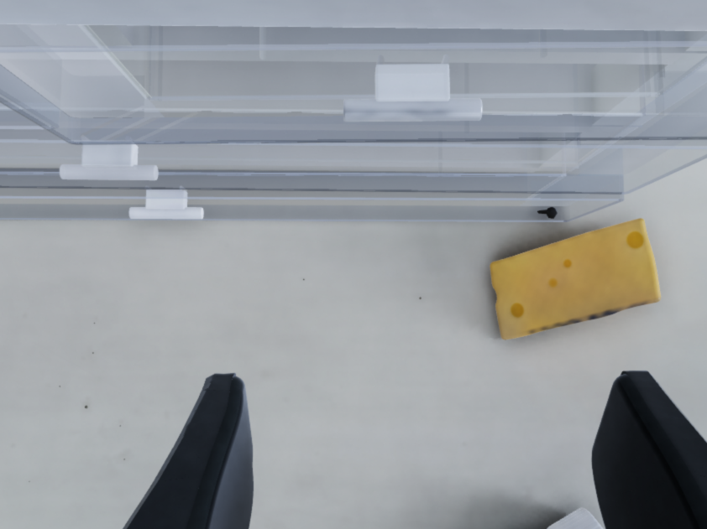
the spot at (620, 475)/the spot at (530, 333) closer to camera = The spot at (620, 475)
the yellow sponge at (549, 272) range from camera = 31.6 centimetres
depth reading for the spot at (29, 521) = 32.9 centimetres
